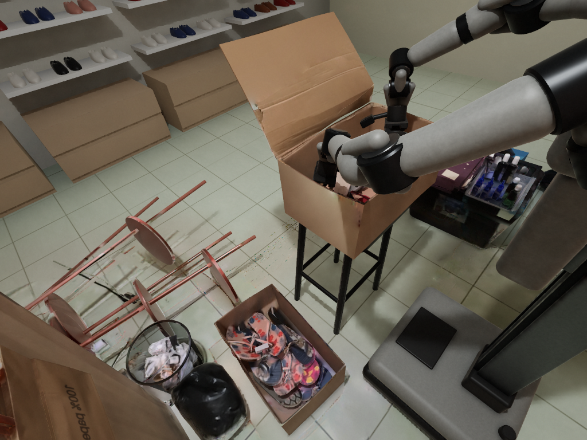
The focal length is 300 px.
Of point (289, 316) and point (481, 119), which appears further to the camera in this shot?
point (289, 316)

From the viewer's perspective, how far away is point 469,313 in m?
1.207

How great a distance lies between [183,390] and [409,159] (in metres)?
1.114

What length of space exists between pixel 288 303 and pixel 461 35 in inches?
42.04

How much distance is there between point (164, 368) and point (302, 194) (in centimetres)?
89.7

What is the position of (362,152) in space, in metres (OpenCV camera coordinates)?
(0.112, -0.109, 0.482)

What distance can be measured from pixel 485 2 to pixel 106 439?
1.096 metres

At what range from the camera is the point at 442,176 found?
4.876 ft

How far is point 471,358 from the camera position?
42.86 inches

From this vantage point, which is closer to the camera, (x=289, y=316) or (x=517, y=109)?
(x=517, y=109)

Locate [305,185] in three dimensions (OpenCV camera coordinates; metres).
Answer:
(0.033, -0.095, 0.828)

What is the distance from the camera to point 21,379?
0.418m

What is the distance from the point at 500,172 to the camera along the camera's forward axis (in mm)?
1478

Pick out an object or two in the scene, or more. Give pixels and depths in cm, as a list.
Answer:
- crumpled white trash (162, 349): 119.6 cm
- copper display rack (153, 242): 138.0 cm
- floral flip flop (238, 342): 119.5 cm

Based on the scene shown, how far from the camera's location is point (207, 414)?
1.019 m

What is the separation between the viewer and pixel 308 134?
92.6 cm

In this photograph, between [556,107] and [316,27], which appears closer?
[556,107]

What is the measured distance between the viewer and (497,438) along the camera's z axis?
0.924 metres
